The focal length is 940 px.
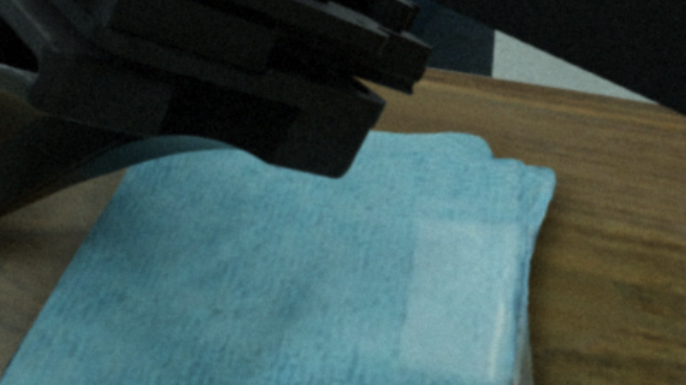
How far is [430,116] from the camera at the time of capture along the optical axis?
0.282 m

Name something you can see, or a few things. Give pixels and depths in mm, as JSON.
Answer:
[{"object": "light blue cloth", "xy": [295, 293], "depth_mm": 210}]

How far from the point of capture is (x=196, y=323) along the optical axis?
205 millimetres

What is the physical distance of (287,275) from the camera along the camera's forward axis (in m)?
0.216

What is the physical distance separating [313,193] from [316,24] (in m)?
0.090

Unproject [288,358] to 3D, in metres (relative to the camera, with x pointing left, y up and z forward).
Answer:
(0.011, -0.035, 0.194)

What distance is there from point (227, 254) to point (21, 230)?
0.205ft

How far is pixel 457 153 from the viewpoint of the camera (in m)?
0.259

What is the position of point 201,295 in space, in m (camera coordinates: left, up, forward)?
(0.032, -0.023, 0.212)

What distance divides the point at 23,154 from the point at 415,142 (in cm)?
10.5

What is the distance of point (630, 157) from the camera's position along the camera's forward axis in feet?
0.856

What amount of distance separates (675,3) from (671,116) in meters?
0.158

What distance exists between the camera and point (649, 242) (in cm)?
23.2

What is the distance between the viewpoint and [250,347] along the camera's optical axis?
0.198m

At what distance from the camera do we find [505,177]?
243mm
